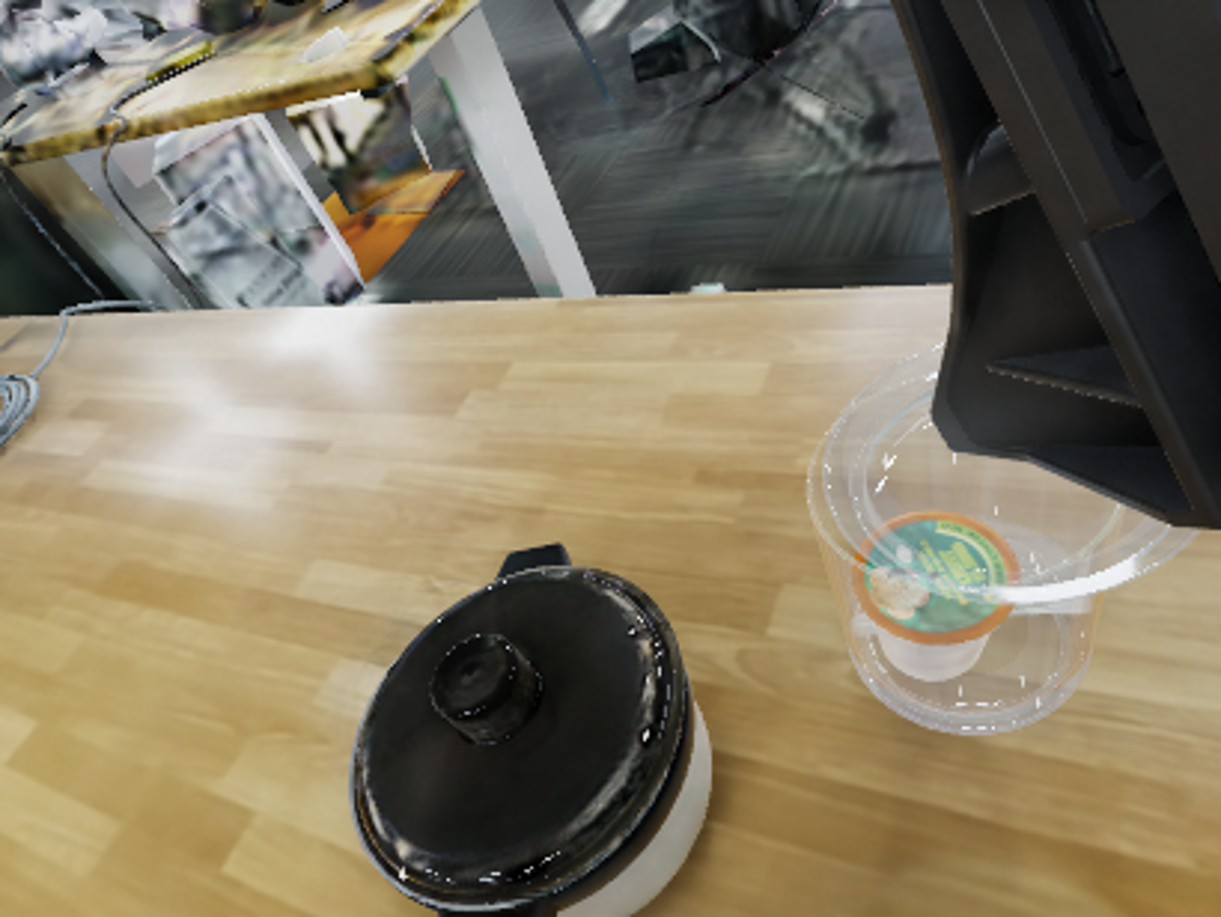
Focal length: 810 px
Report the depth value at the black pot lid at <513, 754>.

256 millimeters.

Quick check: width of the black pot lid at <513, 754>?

121 millimeters.

